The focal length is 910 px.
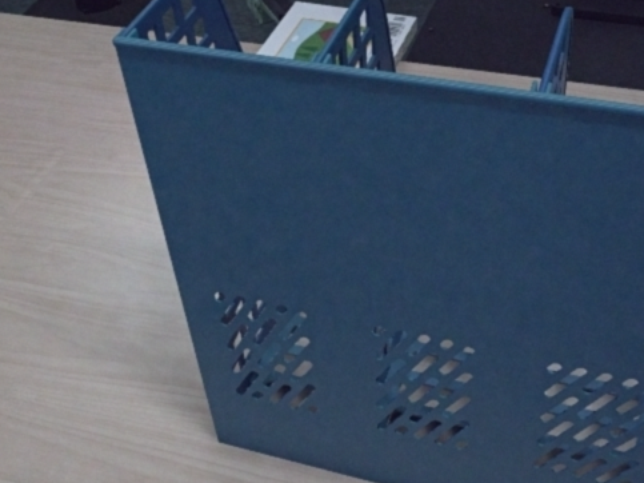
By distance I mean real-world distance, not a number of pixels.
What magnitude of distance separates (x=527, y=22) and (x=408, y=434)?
1028mm

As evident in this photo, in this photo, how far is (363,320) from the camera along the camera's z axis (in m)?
0.43

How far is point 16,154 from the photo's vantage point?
777 mm

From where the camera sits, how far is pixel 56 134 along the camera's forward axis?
2.605ft

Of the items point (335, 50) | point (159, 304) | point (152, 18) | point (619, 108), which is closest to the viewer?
point (619, 108)

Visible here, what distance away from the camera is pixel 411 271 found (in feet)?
1.29

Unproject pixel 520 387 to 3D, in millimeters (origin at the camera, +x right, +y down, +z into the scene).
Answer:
(93, 68, 421)

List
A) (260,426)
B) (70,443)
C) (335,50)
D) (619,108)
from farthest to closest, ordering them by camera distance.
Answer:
(70,443), (260,426), (335,50), (619,108)

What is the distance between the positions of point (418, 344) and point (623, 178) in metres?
0.28

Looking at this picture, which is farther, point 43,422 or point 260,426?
point 43,422

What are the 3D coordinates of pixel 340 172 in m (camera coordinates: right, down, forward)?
(0.008, -0.028, 0.367)

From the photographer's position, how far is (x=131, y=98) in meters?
0.38

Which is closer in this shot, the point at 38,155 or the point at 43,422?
the point at 43,422

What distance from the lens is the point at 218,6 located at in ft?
1.42

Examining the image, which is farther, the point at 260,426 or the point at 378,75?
the point at 260,426

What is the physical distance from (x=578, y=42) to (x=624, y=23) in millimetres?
88

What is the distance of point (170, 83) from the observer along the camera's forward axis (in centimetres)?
36.5

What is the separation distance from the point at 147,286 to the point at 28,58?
14.01 inches

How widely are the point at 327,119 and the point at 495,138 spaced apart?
6.5 centimetres

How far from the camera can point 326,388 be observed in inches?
18.68

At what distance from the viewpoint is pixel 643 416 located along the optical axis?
0.54 metres

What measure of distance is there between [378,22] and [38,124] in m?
0.49

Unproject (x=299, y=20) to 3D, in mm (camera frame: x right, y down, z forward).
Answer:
(-22, -213, 877)
